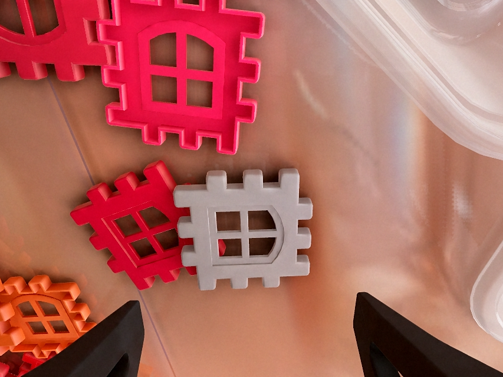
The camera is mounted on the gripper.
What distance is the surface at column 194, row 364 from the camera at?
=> approx. 202 mm
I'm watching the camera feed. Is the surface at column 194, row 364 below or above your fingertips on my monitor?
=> below
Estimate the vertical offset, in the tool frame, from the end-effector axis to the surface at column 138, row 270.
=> down 20 mm
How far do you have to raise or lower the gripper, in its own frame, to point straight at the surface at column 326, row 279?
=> down 25 mm
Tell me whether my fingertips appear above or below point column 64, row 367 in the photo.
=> above
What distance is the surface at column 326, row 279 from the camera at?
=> approx. 166 mm
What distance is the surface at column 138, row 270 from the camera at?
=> approx. 164 mm
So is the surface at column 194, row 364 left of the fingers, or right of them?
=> left
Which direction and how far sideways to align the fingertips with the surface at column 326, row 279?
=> right 36 mm
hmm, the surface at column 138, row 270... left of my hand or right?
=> left
